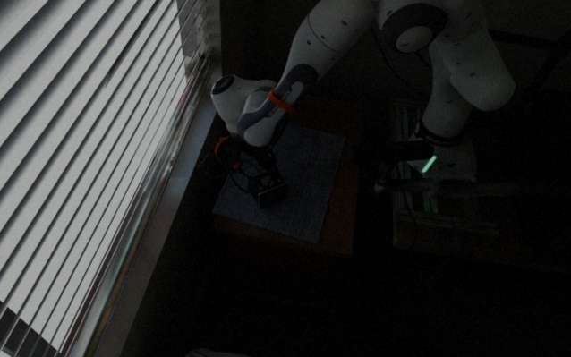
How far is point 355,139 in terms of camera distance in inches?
61.54

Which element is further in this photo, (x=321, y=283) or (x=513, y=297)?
(x=513, y=297)

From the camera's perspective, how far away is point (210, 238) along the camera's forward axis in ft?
5.849

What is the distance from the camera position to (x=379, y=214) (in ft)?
5.097

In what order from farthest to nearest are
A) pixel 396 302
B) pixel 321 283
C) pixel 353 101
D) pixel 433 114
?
pixel 353 101, pixel 396 302, pixel 321 283, pixel 433 114

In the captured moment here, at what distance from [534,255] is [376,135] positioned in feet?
3.531

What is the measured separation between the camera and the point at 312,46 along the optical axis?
881 millimetres

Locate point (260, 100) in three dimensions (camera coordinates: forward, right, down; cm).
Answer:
(102.6, -5.8, -18.2)

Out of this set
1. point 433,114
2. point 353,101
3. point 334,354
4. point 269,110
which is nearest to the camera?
point 269,110

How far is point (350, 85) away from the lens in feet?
6.407

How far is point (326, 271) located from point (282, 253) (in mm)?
169

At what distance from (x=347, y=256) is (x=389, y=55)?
923mm

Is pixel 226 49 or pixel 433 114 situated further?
pixel 226 49

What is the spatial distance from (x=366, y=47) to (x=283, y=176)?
72.0 centimetres

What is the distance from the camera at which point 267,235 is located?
1.296 meters

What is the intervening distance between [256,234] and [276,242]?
63 millimetres

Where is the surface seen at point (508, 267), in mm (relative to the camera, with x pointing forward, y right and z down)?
(1872, 954, 382)

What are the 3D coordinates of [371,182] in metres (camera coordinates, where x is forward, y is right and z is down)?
(2.236, 0.441, 0.018)

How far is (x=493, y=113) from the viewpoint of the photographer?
155.7 centimetres

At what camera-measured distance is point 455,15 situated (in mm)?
849

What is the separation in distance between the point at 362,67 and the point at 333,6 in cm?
107.5

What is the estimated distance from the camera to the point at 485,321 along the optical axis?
1843 millimetres

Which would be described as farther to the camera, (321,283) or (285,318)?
(285,318)
